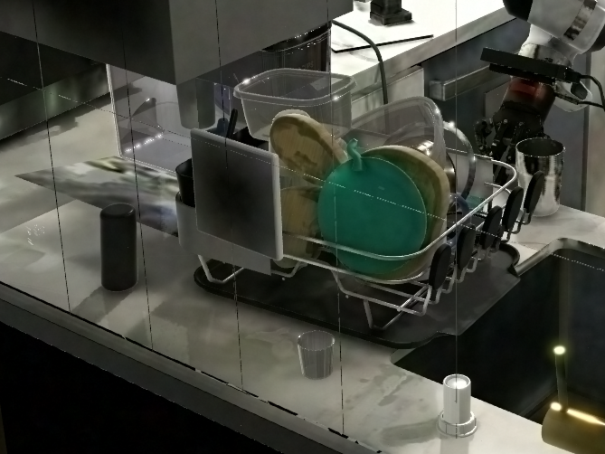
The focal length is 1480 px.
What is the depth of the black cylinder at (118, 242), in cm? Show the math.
True size ≈ 11.4 cm
Endpoints: (118, 203), (119, 291)
Size in the image = √((119 − 118)² + (291 − 203)²) = 88 px
Depth = focal length × true size ÷ size in the image = 1480 × 11.4 ÷ 88 = 191.7 cm
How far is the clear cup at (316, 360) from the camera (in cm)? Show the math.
True size ≈ 5.7 cm
Endpoints: (316, 331), (316, 379)
Size in the image = 379 − 331 = 48 px
Depth = focal length × true size ÷ size in the image = 1480 × 5.7 ÷ 48 = 175.8 cm
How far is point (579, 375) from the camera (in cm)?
210.2
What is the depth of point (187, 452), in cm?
184.9
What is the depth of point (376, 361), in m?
1.75
